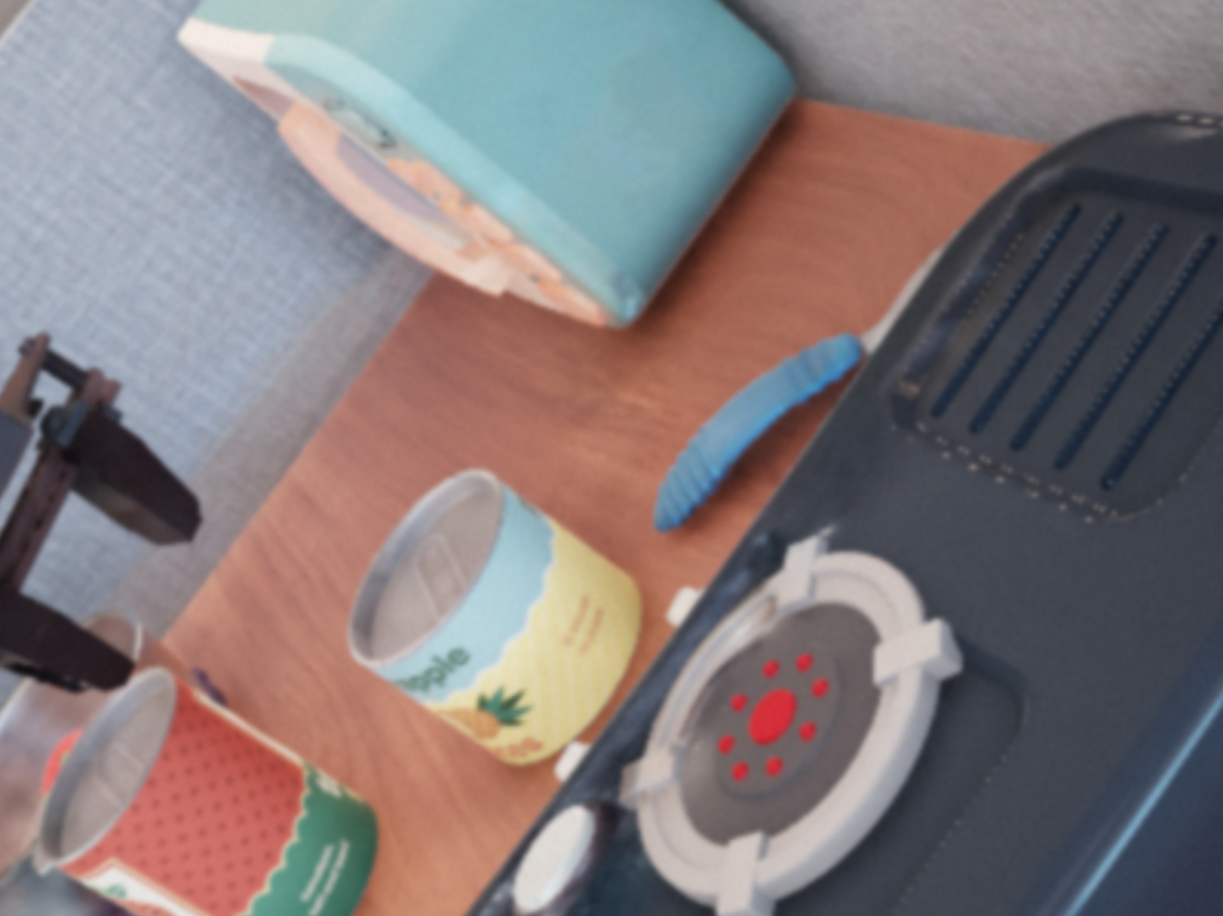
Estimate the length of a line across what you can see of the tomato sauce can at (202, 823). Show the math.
True size: about 10.4 cm
Edge pixels: (68, 753), (358, 905)
Size in the image = sqrt((358 - 68)^2 + (905 - 753)^2) = 327 px
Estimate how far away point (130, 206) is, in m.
0.919
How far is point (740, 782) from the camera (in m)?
0.453
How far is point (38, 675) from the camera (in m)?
0.596
